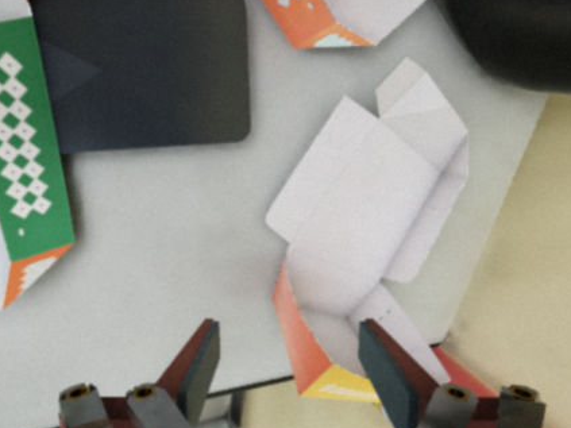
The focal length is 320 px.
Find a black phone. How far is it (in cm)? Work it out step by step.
Position in the image: (169, 62)
Edge pixels: (41, 59), (248, 46)
Size in the image = √((248 - 41)² + (59 - 46)²) = 207 px
Physical size ≈ 9.7 cm
Distance = focal length · physical size / size in the image = 320 · 9.7 / 207 = 15.0 cm
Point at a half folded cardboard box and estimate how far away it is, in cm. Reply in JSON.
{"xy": [386, 196], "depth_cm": 24.9}
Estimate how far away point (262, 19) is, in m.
0.176
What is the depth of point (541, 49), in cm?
18.7
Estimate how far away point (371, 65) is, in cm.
21.0
